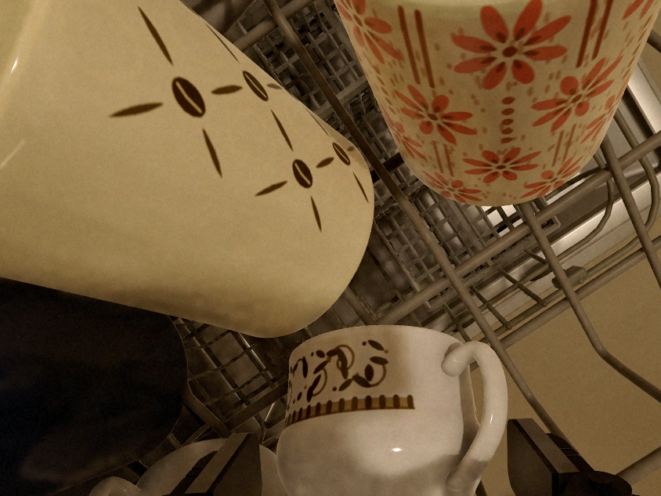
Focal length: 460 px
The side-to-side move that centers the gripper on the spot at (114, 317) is 89 mm left.
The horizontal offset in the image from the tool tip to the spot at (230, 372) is 179 mm left.
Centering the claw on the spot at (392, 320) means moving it 4 mm right and 36 mm up.
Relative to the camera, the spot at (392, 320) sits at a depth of 177 mm.
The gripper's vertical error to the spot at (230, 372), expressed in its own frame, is 84 mm down.
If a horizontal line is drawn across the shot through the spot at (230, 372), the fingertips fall below it.
